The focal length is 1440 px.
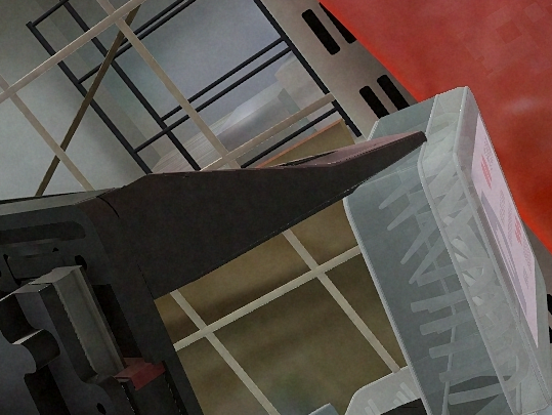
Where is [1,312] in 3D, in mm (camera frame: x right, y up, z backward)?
(-48, -18, -250)

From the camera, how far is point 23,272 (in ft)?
0.884

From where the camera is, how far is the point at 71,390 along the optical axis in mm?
253

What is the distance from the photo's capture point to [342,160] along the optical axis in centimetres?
28.7

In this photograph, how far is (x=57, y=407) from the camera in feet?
0.838

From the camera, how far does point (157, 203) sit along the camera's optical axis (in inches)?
10.04

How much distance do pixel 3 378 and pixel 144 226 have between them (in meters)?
0.038

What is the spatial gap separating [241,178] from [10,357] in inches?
2.12

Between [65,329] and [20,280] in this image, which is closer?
[65,329]

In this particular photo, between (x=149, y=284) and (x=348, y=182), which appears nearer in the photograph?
(x=149, y=284)

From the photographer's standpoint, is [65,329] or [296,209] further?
[296,209]

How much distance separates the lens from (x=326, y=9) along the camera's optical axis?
1.600 feet

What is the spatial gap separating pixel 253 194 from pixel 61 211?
0.126 ft

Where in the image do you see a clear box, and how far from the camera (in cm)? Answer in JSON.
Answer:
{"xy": [473, 282], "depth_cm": 28.5}

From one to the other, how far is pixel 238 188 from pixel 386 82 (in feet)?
0.769

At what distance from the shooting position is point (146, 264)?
252mm

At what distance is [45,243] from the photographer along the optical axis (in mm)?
259

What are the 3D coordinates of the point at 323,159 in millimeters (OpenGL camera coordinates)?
(10, 10, -304)
